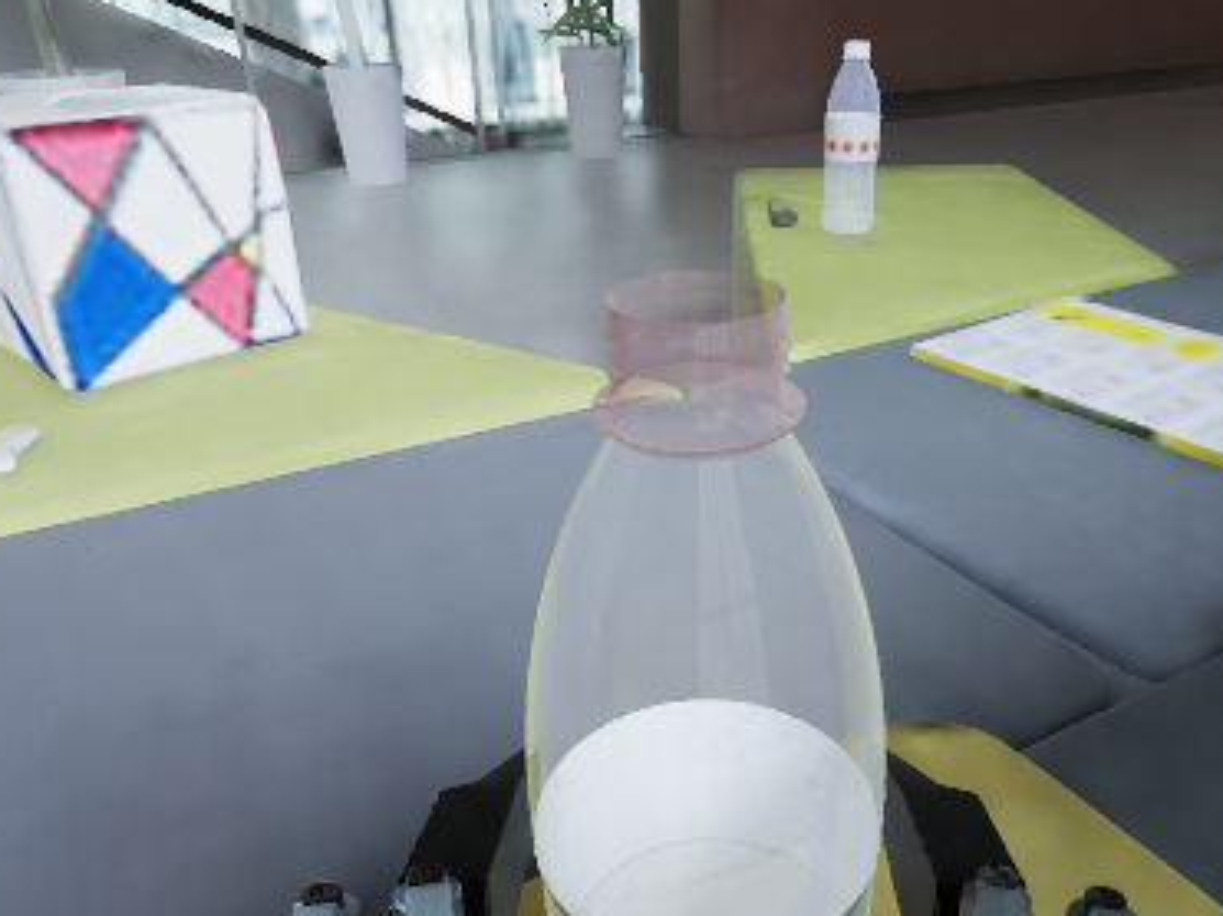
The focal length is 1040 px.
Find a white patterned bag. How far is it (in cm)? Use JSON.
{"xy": [186, 268], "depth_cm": 86.6}
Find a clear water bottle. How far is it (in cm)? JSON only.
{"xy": [716, 594], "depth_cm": 14.7}
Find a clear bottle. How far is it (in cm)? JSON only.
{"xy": [848, 202], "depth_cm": 127.1}
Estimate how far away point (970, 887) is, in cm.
14.2
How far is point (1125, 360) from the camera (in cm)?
85.8
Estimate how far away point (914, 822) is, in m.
0.162
